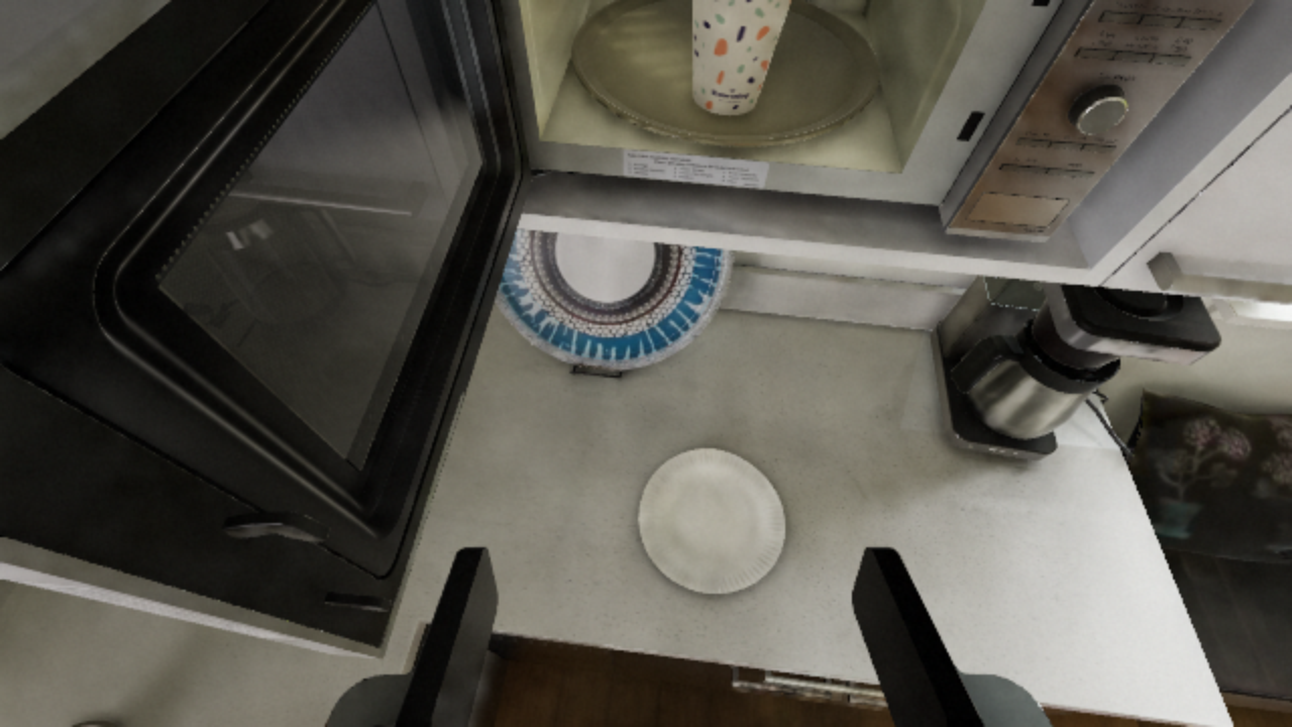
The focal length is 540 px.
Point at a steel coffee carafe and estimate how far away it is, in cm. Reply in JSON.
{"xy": [1004, 372], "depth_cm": 85.2}
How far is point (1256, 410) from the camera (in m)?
1.210
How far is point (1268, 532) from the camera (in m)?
1.137
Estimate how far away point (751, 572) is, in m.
0.800
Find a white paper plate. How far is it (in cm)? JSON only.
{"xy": [703, 548], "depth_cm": 83.2}
